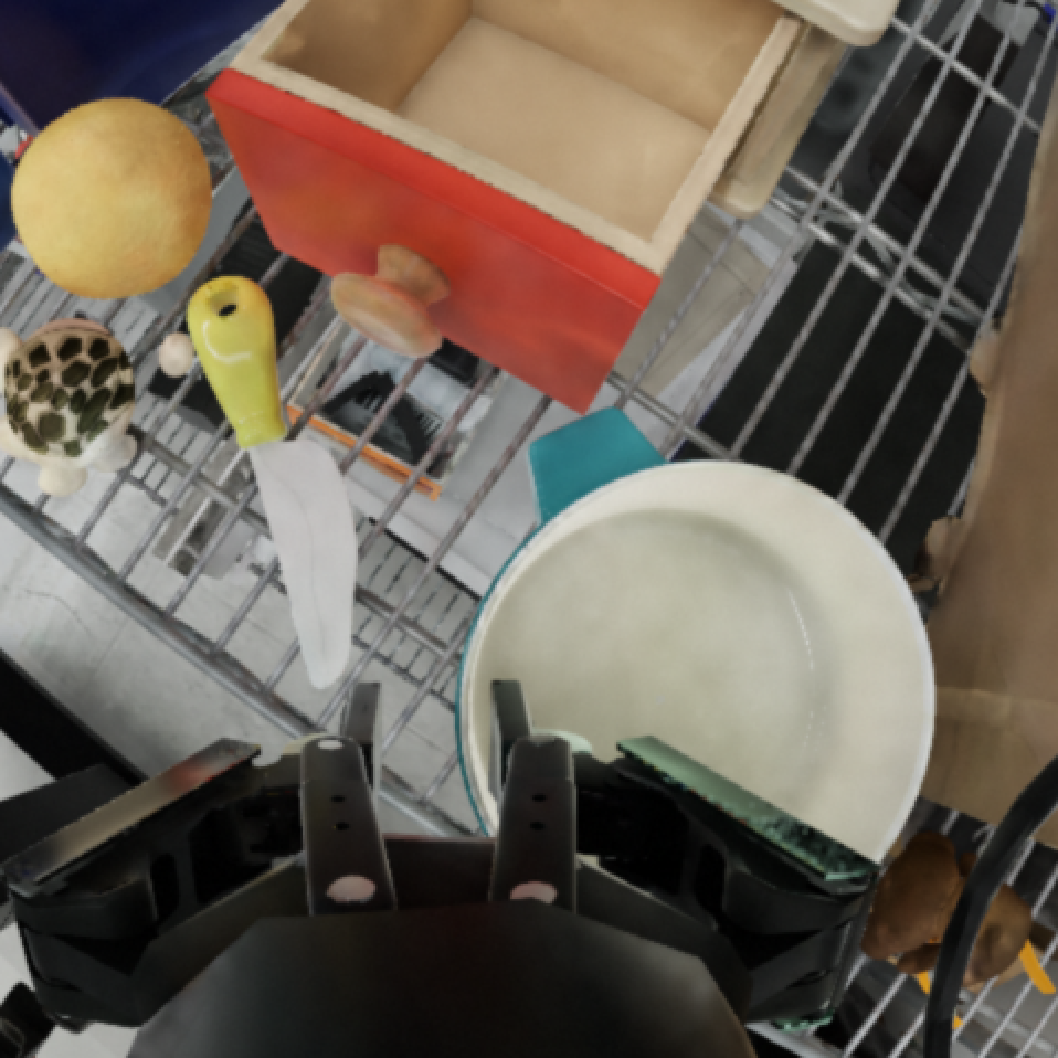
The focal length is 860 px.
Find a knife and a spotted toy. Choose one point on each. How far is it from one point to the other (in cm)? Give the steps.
Knife: at (292, 506), depth ≈ 25.9 cm
Spotted toy: at (45, 374), depth ≈ 23.9 cm
Offset in the image plane ≈ 8.5 cm
Depth offset = 25.9 - 23.9 = 2.0 cm
Total distance = √(offset in the image plane² + depth offset²) = √(8.5² + 2.0²) = 8.7 cm
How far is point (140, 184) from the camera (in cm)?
21.8
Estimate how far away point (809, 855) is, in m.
0.118
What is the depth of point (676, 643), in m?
0.256
